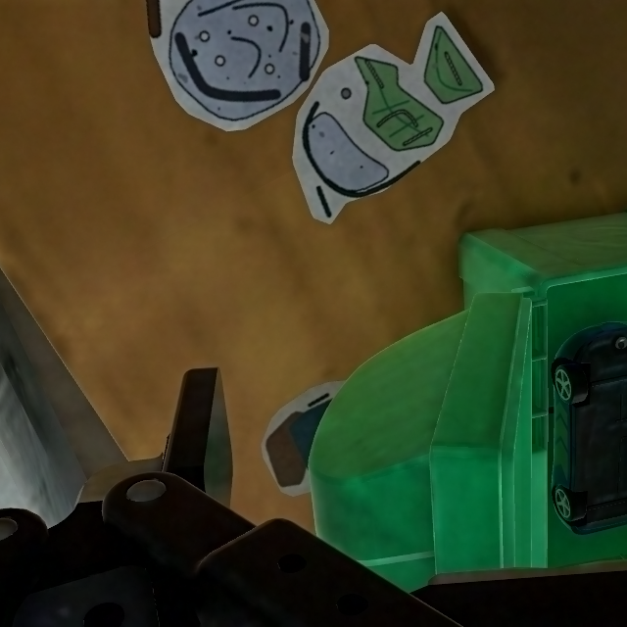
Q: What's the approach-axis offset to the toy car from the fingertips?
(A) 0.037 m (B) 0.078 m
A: B
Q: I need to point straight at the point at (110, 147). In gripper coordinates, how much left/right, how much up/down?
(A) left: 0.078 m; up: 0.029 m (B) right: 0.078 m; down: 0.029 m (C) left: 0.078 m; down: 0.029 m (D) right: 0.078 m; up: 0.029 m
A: A
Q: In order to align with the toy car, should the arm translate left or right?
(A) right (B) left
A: A
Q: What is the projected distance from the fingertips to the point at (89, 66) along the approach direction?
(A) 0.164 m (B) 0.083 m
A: B
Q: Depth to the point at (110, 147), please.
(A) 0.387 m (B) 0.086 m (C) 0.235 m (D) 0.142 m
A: C
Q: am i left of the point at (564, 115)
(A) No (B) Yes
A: B
